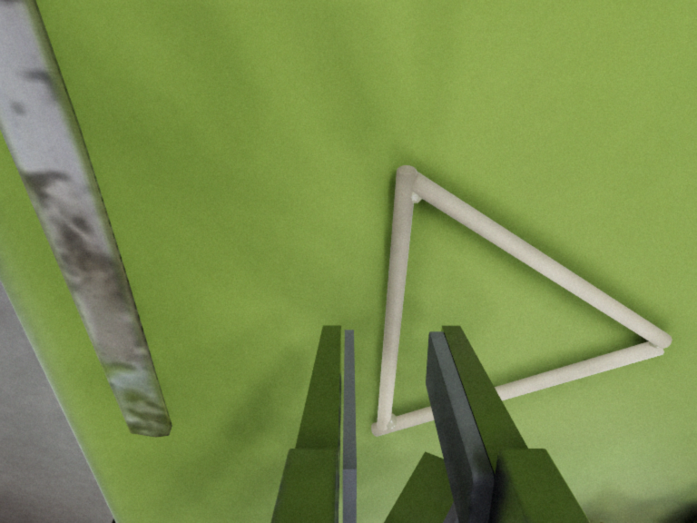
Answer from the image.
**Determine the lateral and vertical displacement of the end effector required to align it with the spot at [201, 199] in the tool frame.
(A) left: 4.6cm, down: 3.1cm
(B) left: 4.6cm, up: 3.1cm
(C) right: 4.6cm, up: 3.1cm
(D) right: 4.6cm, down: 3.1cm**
B

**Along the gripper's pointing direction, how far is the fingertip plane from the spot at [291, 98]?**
1.6cm

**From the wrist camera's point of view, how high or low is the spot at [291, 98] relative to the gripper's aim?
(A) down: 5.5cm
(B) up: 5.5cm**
B

